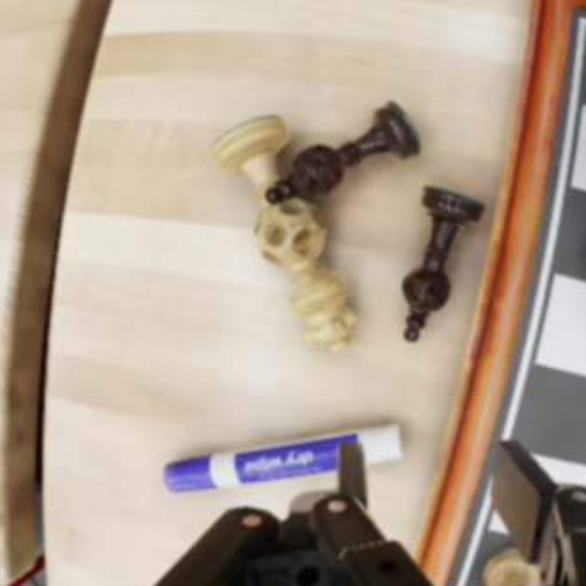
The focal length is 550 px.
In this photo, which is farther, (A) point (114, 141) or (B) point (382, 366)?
(A) point (114, 141)

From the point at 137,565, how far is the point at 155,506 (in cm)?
4.3

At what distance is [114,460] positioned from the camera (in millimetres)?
285

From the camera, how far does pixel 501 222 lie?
22.8 cm

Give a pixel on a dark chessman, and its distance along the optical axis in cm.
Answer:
[434, 292], 22.9 cm

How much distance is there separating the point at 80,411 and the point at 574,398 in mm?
254

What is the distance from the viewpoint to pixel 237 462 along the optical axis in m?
0.251

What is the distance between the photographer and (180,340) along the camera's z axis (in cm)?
27.6

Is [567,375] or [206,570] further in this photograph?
[567,375]

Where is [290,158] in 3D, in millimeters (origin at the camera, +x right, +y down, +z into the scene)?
(-2, -65, 263)

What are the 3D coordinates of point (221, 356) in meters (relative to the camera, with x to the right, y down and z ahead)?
(-0.036, 0.031, 0.271)

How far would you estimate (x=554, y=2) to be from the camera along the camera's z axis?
0.217 metres

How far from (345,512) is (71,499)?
0.244 meters

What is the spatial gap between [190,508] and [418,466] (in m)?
0.123

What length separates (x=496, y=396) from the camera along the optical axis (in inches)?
8.76

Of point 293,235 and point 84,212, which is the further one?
point 84,212

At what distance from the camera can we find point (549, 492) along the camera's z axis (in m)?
0.117

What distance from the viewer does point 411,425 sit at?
0.250m
